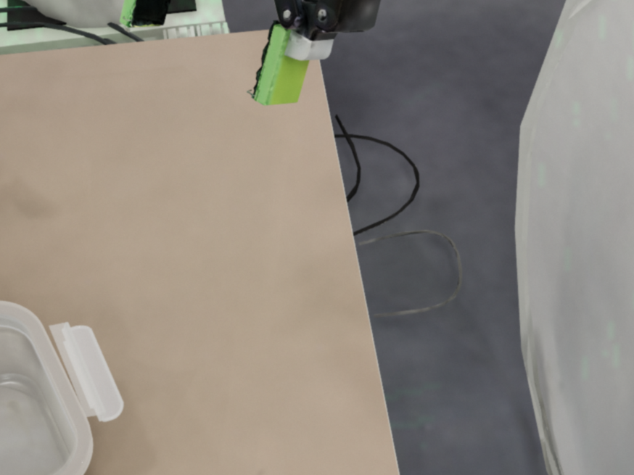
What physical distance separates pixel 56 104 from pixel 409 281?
1111mm

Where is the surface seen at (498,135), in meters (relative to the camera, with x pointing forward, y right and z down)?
(2.178, 0.302, -0.169)

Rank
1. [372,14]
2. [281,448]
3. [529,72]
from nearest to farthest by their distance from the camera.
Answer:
[372,14]
[281,448]
[529,72]

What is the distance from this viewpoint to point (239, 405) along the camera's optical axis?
763mm

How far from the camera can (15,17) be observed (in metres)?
1.174

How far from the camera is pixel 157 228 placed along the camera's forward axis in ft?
2.796

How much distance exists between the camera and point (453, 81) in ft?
7.433

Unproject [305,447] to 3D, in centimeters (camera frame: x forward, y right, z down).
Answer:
(74.4, -0.6, 11.9)

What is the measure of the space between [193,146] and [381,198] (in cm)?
120.3

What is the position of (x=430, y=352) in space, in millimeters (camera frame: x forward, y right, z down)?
(1893, 164, 166)

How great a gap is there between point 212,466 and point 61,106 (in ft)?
1.042

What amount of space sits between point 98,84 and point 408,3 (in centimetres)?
153.1

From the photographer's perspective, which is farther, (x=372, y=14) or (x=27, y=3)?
(x=27, y=3)

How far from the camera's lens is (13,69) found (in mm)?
953

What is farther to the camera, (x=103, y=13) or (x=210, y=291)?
(x=103, y=13)

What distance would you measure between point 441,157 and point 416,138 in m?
0.058

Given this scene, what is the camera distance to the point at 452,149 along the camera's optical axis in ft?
7.081

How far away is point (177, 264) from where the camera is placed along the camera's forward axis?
2.731ft

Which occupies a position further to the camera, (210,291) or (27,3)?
(27,3)

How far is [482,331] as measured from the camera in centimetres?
191.6

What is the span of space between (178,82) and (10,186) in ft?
0.482

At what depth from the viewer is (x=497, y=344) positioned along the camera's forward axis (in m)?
1.901

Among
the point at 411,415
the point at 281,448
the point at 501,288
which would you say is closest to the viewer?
the point at 281,448
